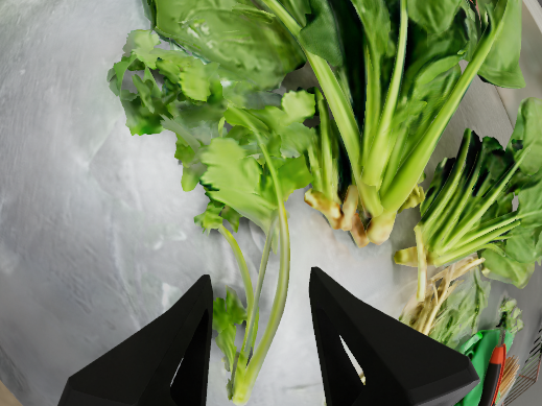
How much do I need to move up or down, in my own frame, to center the gripper on the small herb sprig @ (245, 180) (millimeters)? Reply in plain English.
In the gripper frame, the small herb sprig @ (245, 180)'s up/down displacement from the approach line is 40 mm up.
Which one is the hand closer to, the spinach plant @ (523, 241) or the surface at (430, 74)? Reply in plain English.
Between the spinach plant @ (523, 241) and the surface at (430, 74), the end effector is closest to the surface at (430, 74).
In the image from the wrist camera, what shift lines the gripper up on the surface at (97, 14) (millimeters)? Reply in plain English.
To center the surface at (97, 14) on the tool axis, the gripper moves 104 mm to the left and 137 mm up.
How far must I push the gripper forward so the fingertips line up with the small herb sprig @ (245, 180) (millimeters)? Reply in plain English.
The approach depth from the fingertips to the small herb sprig @ (245, 180) is about 19 mm.
How much does the wrist need to advance for the fingertips to be even with the surface at (97, 14) (millimeters)? Reply in plain English.
Projected onto the approach axis, the distance from the fingertips to the surface at (97, 14) comes to 83 mm.
How much do the fingers need to go left or right to get in line with the small herb sprig @ (245, 180) (millimeters)? Reply in plain English.
The off-center distance of the small herb sprig @ (245, 180) from the gripper centerline is 5 mm to the left.
